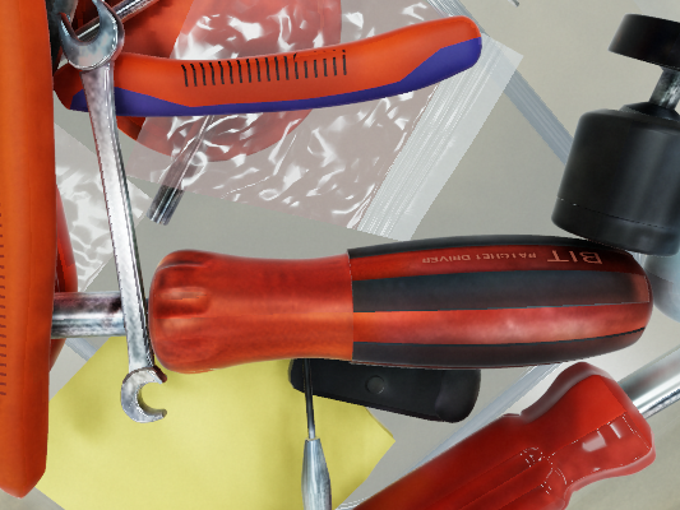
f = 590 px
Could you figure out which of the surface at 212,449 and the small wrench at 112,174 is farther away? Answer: the surface at 212,449
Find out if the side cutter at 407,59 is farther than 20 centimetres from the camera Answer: no
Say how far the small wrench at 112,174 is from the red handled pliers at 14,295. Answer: 3.0 centimetres
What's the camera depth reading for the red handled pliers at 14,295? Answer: 11.1 centimetres
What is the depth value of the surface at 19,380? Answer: 11.6 centimetres
